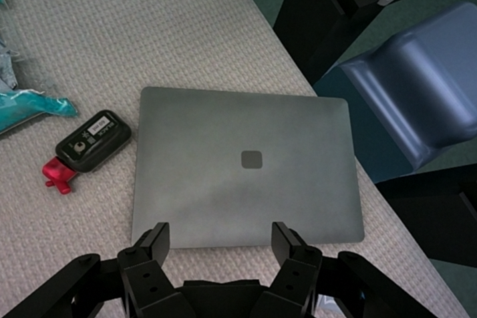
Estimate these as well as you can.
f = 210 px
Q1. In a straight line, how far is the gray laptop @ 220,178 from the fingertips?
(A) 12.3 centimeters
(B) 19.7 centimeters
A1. A

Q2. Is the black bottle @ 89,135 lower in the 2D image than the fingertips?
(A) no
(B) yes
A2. A

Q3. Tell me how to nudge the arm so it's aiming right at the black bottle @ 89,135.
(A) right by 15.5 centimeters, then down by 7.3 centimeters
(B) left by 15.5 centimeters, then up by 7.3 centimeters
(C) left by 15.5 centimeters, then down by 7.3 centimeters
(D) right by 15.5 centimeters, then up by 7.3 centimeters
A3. B

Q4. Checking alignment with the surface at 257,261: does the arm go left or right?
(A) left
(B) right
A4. B

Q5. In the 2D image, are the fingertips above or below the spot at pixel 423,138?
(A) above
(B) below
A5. B

